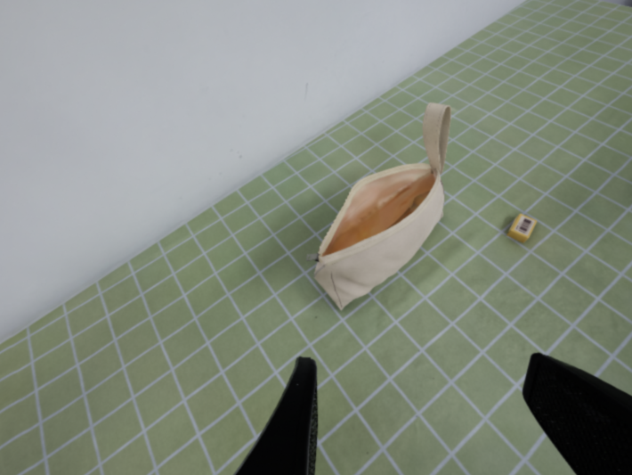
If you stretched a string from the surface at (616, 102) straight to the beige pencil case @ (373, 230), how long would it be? That's roughly 19.5 inches.
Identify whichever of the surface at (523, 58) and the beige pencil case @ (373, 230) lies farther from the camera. The surface at (523, 58), by depth.
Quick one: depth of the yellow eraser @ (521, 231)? The camera is 14.2 inches from the yellow eraser @ (521, 231).
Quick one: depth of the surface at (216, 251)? About 16.3 inches.
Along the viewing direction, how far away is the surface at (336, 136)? Its depth is about 20.3 inches.
